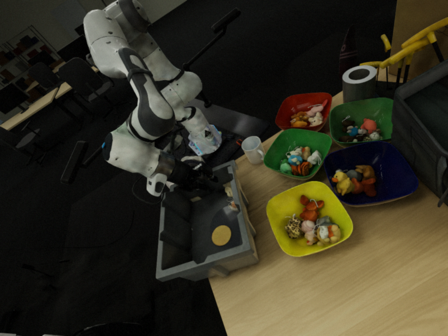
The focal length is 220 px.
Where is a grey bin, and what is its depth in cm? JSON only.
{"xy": [180, 248], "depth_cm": 73.7}
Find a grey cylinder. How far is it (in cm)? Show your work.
Position in the image: (358, 89)
Opposite edges: (359, 66), (360, 100)
Size in pixels = √((360 − 359)² + (100 − 66)²) = 34 px
Real size ≈ 12.1 cm
Depth = focal length × real size ÷ size in pixels = 220 × 12.1 ÷ 34 = 78.3 cm
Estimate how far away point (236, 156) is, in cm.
114.6
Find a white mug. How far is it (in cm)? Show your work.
Position in the image: (253, 144)
Opposite edges: (248, 137), (260, 162)
Size in pixels = √((260 − 248)² + (162 − 137)²) = 28 px
Real size ≈ 11.2 cm
Depth = focal length × real size ÷ size in pixels = 220 × 11.2 ÷ 28 = 88.0 cm
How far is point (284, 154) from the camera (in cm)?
85.4
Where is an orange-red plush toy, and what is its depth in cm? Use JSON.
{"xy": [371, 192], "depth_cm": 64.1}
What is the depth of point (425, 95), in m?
0.479
